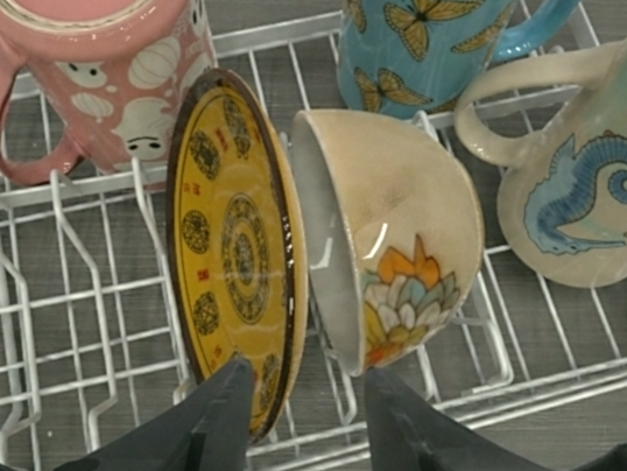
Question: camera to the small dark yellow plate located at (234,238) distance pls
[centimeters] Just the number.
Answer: 24.6

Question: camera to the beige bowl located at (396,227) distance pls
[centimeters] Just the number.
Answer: 19.1

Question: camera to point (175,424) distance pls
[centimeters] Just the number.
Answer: 9.2

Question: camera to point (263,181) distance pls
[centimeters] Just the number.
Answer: 20.9

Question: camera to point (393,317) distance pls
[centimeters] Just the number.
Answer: 19.6

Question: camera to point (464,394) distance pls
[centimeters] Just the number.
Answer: 26.9

